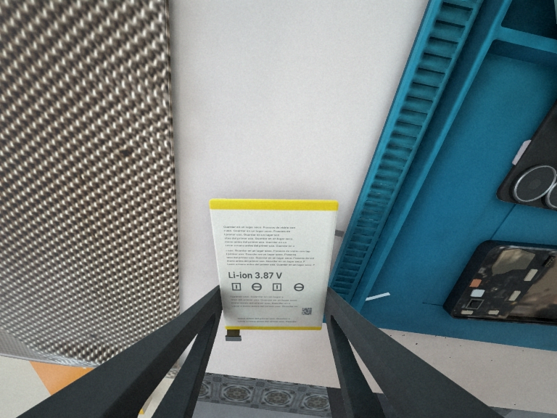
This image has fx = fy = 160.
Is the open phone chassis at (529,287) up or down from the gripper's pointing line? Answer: Down.
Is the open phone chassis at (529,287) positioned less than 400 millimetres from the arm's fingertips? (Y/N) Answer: Y.
